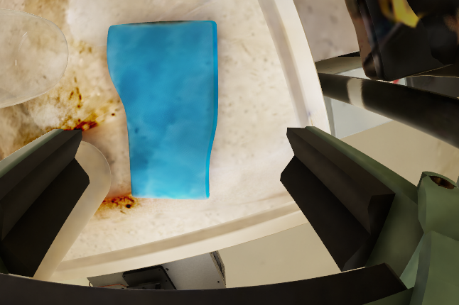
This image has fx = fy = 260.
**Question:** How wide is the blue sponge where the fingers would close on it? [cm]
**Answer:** Side to side, the width of the blue sponge is about 6.2 cm.

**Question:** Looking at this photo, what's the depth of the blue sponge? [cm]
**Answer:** Looking through the camera, the blue sponge is about 16.8 cm away.

